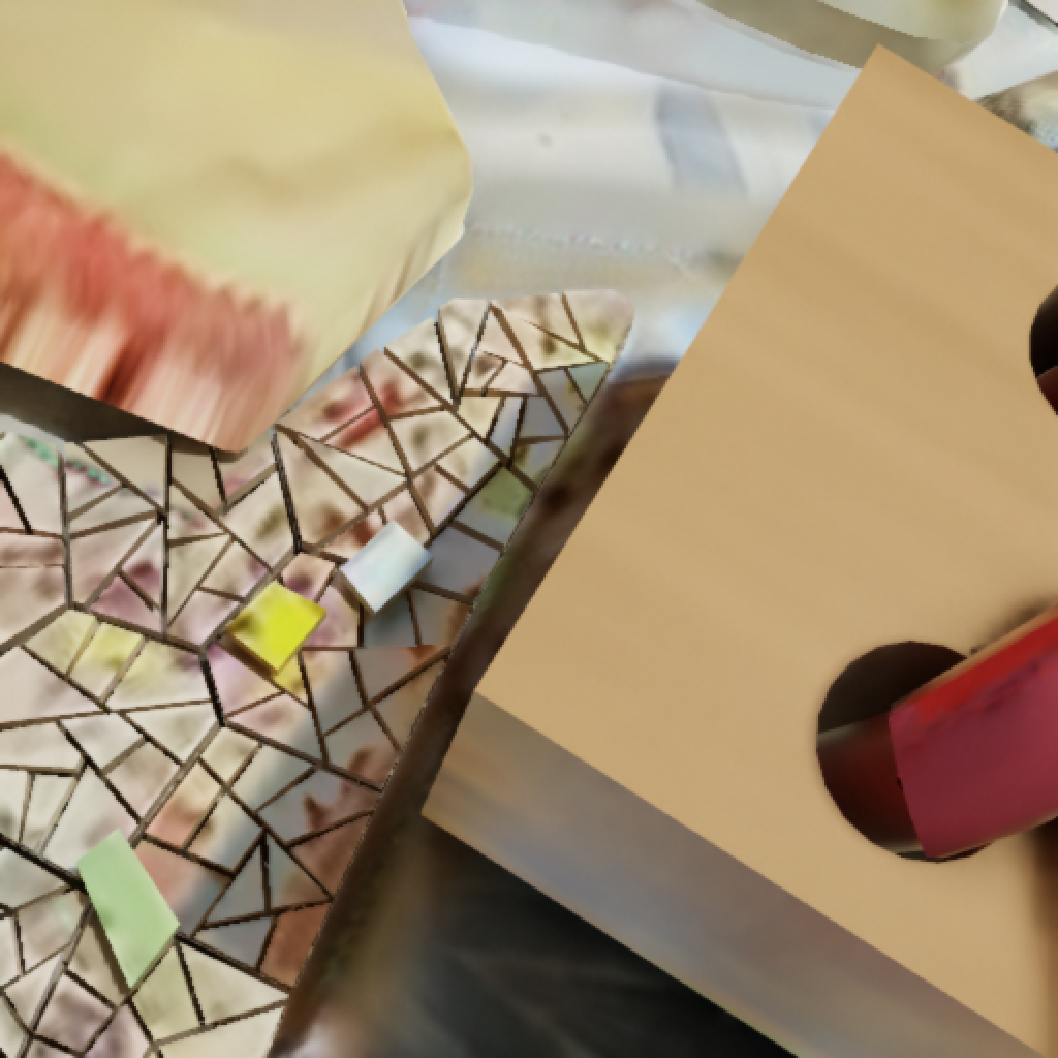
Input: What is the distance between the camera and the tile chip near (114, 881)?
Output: 8.2 inches
